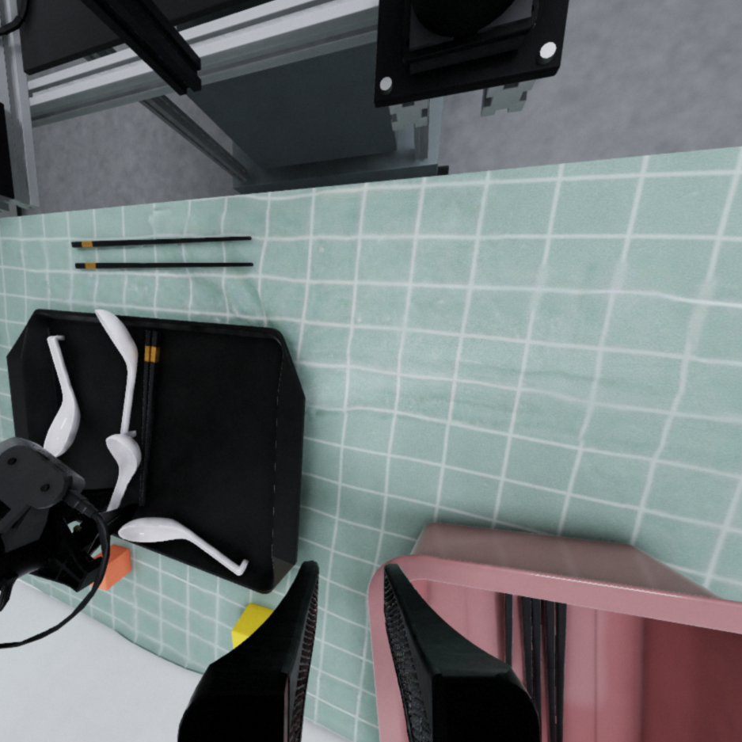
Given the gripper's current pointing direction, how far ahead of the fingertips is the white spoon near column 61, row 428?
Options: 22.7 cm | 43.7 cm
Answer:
22.7 cm
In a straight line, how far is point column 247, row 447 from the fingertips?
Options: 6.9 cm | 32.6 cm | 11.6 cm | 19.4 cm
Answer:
19.4 cm
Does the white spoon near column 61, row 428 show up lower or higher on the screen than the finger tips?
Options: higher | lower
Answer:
higher
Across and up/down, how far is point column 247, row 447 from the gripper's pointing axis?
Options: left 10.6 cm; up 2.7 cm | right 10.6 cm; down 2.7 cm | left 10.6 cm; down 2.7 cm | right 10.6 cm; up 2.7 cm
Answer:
left 10.6 cm; up 2.7 cm
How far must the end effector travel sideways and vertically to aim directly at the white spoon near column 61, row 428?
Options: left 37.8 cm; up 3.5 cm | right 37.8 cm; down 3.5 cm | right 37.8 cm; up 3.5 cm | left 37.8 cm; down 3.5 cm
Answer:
left 37.8 cm; up 3.5 cm
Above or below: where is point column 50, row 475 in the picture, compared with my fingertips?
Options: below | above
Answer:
above
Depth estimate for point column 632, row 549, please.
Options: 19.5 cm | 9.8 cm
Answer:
19.5 cm
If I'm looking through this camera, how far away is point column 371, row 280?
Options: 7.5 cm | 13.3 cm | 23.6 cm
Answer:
23.6 cm
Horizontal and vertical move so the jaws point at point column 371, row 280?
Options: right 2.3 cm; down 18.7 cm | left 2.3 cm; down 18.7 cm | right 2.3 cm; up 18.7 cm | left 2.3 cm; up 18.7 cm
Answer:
right 2.3 cm; up 18.7 cm
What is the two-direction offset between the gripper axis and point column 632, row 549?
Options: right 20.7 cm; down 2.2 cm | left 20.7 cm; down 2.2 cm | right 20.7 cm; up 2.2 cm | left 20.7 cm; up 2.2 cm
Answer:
right 20.7 cm; down 2.2 cm
